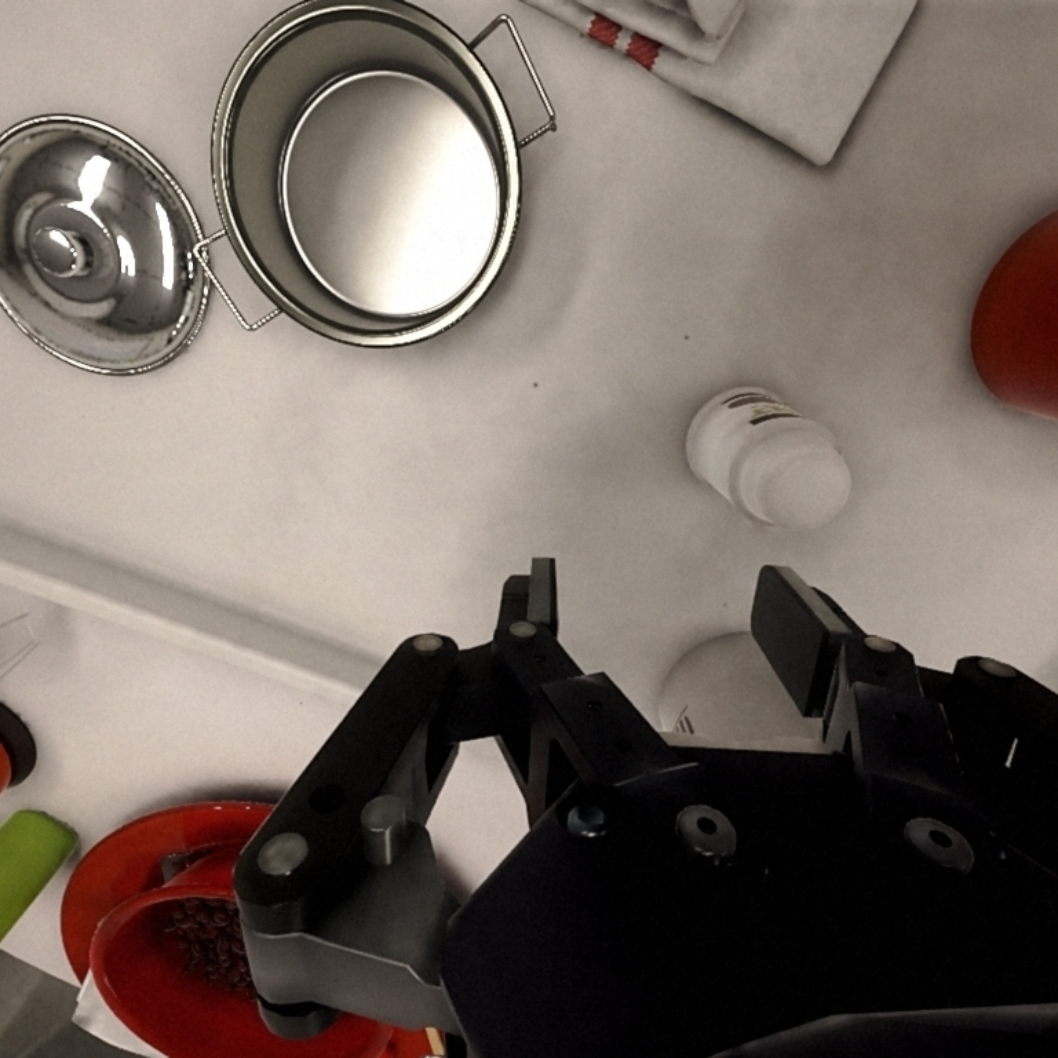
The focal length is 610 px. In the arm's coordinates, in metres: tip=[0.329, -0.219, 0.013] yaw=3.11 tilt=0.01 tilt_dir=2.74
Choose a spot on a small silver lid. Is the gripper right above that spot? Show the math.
Small silver lid: pixel (36, 229)
Going straight down, the gripper lands at: (606, 478)
Gap right in the picture ≈ -0.220 m
Gap up in the picture ≈ 0.093 m
Picture right, in the arm's axes = (cos(yaw), sin(yaw)) = (cos(3.11), sin(3.11)) = (-1.000, 0.032)
Picture up, in the arm's axes = (-sin(yaw), cos(yaw)) = (-0.032, -1.000)
Move = gap right × picture right + gap up × picture up = -0.220 × (-1.000, 0.032) + 0.093 × (-0.032, -1.000) = (0.217, -0.100) m
Target = tip + move = (0.329, -0.219) + (0.217, -0.100) = (0.546, -0.319) m
Distance to move = √(0.217² + (-0.100)²) = 0.239 m
Lined up (within 0.02 m)? 0.239 ≥ 0.02, so no
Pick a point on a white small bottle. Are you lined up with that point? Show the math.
White small bottle: pixel (806, 474)
Going straight down, the gripper lands at: (606, 478)
Gap right in the picture ≈ 0.053 m
Gap up in the picture ≈ 0.024 m
Picture right, in the arm's axes = (cos(yaw), sin(yaw)) = (cos(3.11), sin(3.11)) = (-1.000, 0.032)
Picture up, in the arm's axes = (-sin(yaw), cos(yaw)) = (-0.032, -1.000)
Move = gap right × picture right + gap up × picture up = 0.053 × (-1.000, 0.032) + 0.024 × (-0.032, -1.000) = (-0.054, -0.022) m
Target = tip + move = (0.329, -0.219) + (-0.054, -0.022) = (0.275, -0.241) m
Distance to move = √((-0.054)² + (-0.022)²) = 0.058 m
Lined up (within 0.02 m)? 0.058 ≥ 0.02, so no
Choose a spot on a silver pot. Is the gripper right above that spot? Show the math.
Silver pot: pixel (412, 239)
Going straight down, the gripper lands at: (606, 478)
Gap right in the picture ≈ -0.081 m
Gap up in the picture ≈ 0.093 m
Picture right, in the arm's axes = (cos(yaw), sin(yaw)) = (cos(3.11), sin(3.11)) = (-1.000, 0.032)
Picture up, in the arm's axes = (-sin(yaw), cos(yaw)) = (-0.032, -1.000)
Move = gap right × picture right + gap up × picture up = -0.081 × (-1.000, 0.032) + 0.093 × (-0.032, -1.000) = (0.078, -0.096) m
Target = tip + move = (0.329, -0.219) + (0.078, -0.096) = (0.407, -0.315) m
Distance to move = √(0.078² + (-0.096)²) = 0.124 m
Lined up (within 0.02 m)? 0.124 ≥ 0.02, so no
